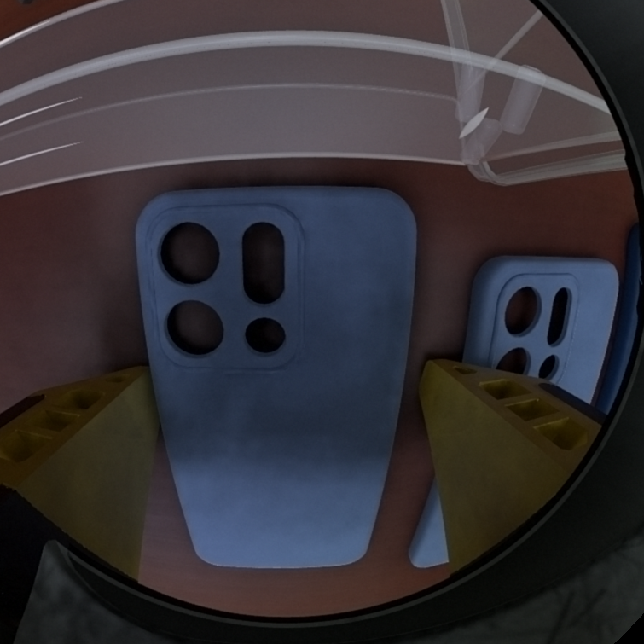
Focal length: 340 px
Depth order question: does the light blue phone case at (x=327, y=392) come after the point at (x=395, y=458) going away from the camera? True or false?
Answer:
False.
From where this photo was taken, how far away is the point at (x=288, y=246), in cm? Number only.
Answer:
7.8
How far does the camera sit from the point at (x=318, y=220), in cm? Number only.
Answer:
7.8
